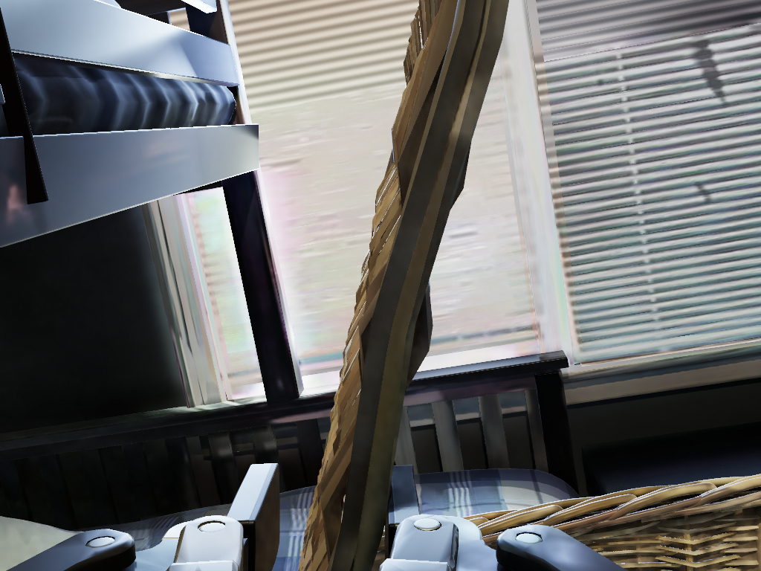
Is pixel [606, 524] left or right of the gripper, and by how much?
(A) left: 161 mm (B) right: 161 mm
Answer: B
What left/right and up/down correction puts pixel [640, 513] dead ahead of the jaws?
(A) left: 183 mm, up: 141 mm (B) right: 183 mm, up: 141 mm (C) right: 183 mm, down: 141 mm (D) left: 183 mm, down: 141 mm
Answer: C
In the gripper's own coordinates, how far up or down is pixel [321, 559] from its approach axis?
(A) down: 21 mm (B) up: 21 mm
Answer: A
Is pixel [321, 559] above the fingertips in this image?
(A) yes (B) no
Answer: B
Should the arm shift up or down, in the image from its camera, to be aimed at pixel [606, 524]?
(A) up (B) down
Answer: B
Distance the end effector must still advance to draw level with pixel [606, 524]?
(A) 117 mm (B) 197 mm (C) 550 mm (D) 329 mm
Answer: D
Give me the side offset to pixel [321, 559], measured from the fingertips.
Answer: left: 4 mm
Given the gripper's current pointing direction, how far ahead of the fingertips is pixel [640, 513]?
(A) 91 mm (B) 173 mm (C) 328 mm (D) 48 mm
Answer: C
